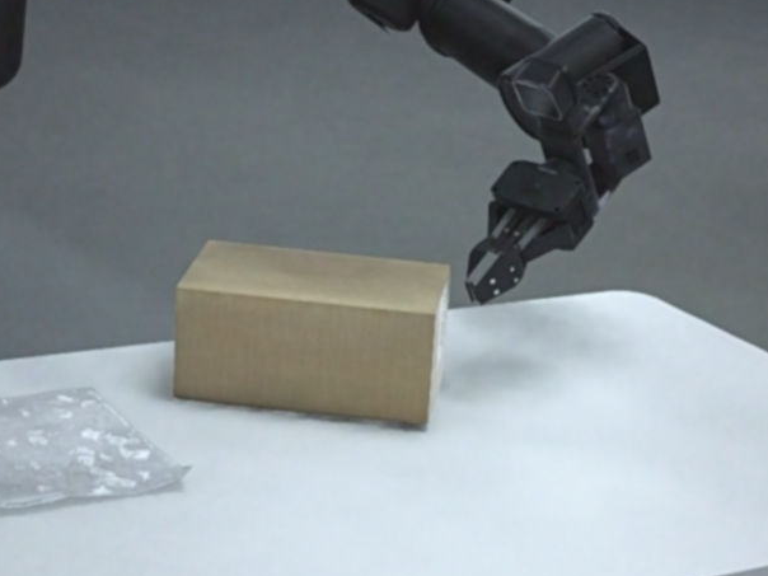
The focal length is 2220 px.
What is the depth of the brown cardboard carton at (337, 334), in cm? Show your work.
Actual span ~ 23.1 cm
Edge pixels: (175, 318), (444, 346)
Span in pixels = sqrt((444 - 175)**2 + (346 - 318)**2) = 270 px
Distance from the camera = focal length * actual span / span in pixels = 2220 * 23.1 / 270 = 189.9 cm
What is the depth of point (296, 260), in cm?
196.6
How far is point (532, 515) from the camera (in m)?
1.743
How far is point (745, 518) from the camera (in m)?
1.779
